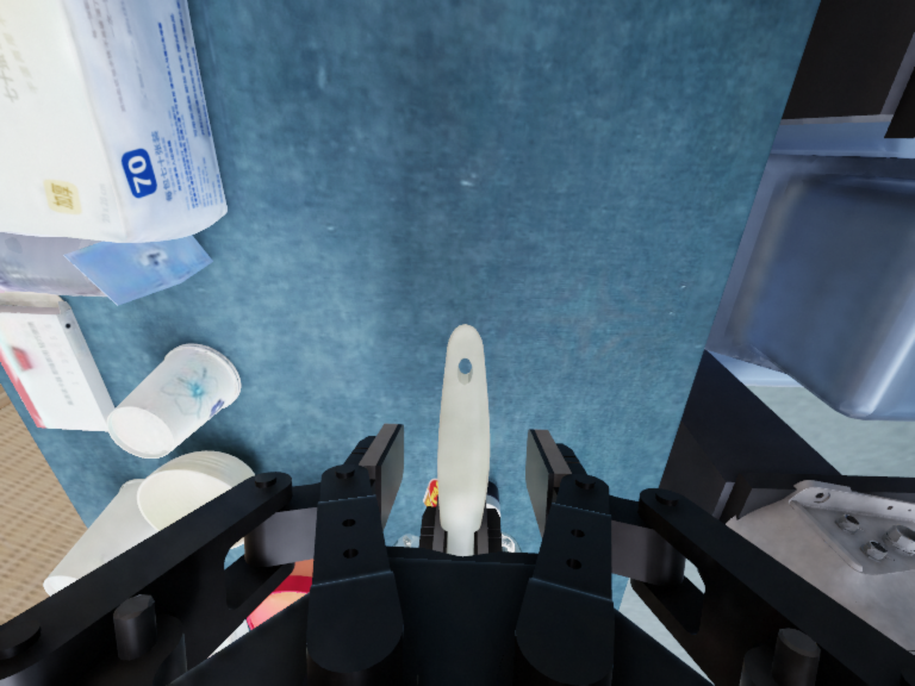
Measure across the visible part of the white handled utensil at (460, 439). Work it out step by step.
Physical span ~ 2.2 cm
Opposite edges: (438, 436), (489, 444)
Span in the image = sqrt((489 - 438)**2 + (444 - 436)**2) = 52 px
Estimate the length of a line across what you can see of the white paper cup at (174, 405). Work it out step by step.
Physical span ~ 6.1 cm
Opposite edges: (146, 377), (197, 428)
Span in the image = sqrt((197 - 146)**2 + (428 - 377)**2) = 72 px
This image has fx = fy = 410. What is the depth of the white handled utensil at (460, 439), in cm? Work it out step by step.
Depth = focal length * physical span / span in the image = 410 * 2.2 / 52 = 17.3 cm
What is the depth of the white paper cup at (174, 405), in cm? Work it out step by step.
Depth = focal length * physical span / span in the image = 410 * 6.1 / 72 = 34.7 cm
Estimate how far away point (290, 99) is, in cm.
29.9
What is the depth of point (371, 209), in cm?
33.3
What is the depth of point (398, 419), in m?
0.430
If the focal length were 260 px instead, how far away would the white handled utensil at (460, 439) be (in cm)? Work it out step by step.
Depth = focal length * physical span / span in the image = 260 * 2.2 / 52 = 11.0 cm
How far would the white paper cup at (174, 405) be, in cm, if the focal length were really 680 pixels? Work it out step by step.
Depth = focal length * physical span / span in the image = 680 * 6.1 / 72 = 57.6 cm
